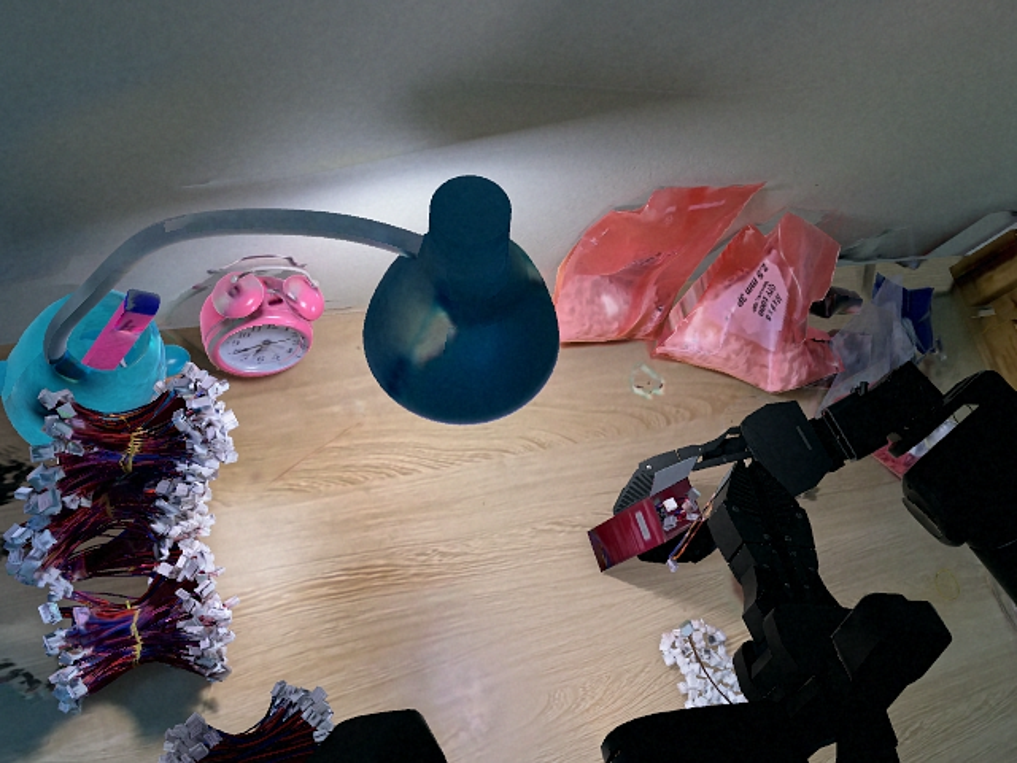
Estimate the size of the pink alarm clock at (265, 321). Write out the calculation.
Real size ≈ 8.8 cm
Edges: (200, 321), (313, 321)
Size in pixels = 313 - 200 = 113 px
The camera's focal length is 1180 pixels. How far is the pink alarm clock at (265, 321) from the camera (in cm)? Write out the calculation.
Distance from the camera = focal length * real size / size in pixels = 1180 * 8.8 / 113 = 91.9 cm
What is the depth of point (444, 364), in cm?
68.7
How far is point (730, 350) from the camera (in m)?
1.17
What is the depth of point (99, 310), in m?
0.85
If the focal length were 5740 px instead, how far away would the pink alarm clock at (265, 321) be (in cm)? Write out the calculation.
Distance from the camera = focal length * real size / size in pixels = 5740 * 8.8 / 113 = 447.0 cm
